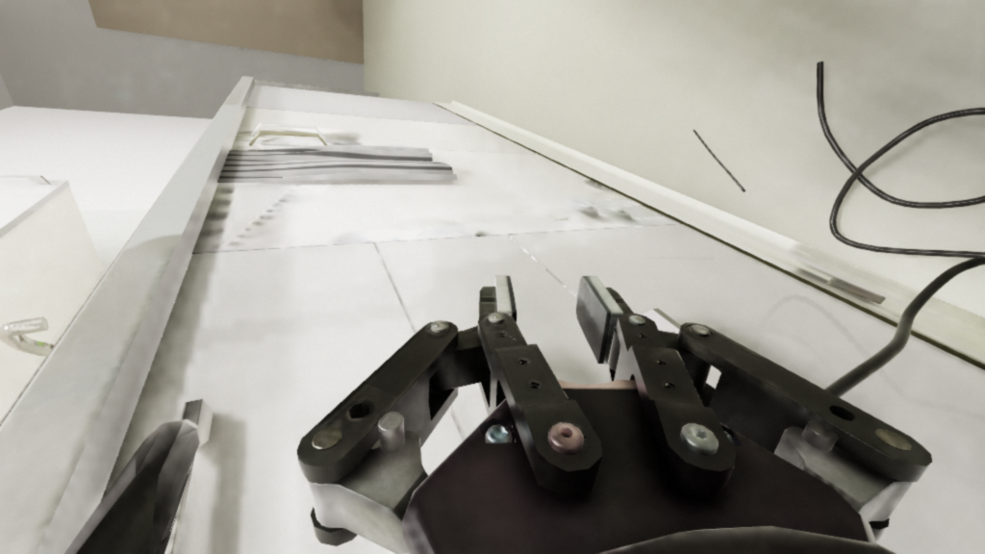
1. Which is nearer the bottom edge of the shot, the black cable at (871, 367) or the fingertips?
the black cable at (871, 367)
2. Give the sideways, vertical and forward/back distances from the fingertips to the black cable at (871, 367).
24.0 cm right, 8.6 cm down and 5.2 cm forward
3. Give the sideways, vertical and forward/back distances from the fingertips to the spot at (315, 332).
16.8 cm left, 9.5 cm down and 12.6 cm forward
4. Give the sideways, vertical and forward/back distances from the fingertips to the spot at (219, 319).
24.6 cm left, 8.4 cm down and 12.9 cm forward
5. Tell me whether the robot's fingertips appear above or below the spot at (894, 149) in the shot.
below
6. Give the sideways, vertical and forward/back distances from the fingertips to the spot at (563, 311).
5.9 cm right, 12.0 cm down and 19.9 cm forward
